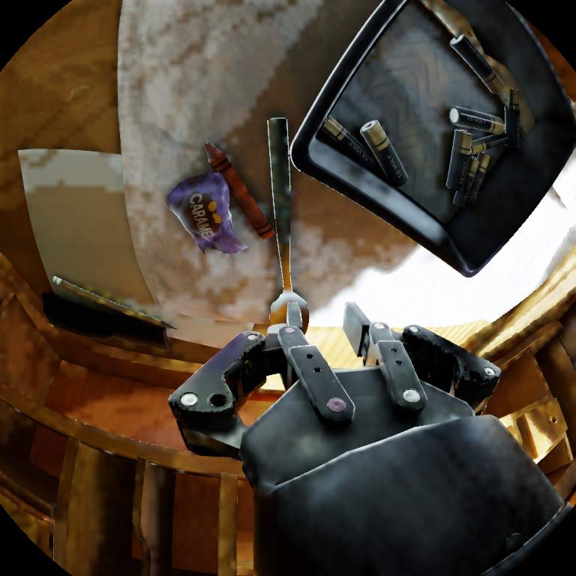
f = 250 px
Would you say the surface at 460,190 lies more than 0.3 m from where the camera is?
no
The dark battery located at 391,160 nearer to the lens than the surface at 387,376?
no
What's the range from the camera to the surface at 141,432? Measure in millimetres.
Looks like 294 mm.
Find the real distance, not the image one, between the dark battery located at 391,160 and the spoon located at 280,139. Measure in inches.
Roughly 2.9 in.
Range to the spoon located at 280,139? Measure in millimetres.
It's 140 mm away.
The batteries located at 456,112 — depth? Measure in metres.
Around 0.110 m.
